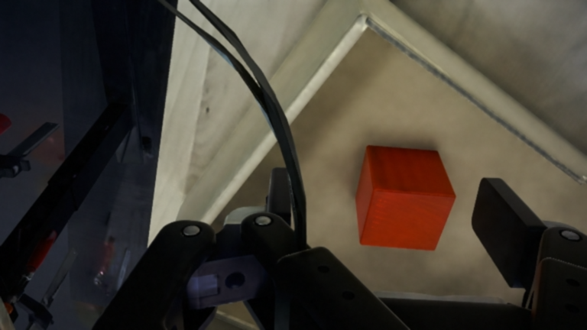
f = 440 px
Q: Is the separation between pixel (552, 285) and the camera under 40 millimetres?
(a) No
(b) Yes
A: a
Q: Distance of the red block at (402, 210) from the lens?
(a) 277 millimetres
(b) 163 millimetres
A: a
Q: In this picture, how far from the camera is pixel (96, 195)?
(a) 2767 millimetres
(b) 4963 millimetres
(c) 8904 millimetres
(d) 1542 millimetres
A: d
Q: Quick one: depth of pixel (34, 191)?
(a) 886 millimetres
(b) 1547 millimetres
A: b
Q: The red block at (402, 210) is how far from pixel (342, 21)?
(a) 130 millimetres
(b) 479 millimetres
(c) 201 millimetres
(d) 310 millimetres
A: a
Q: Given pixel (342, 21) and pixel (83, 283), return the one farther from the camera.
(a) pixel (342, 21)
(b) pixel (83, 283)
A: b
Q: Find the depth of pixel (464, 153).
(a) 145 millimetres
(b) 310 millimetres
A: b
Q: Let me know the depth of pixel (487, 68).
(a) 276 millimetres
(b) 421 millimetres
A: a
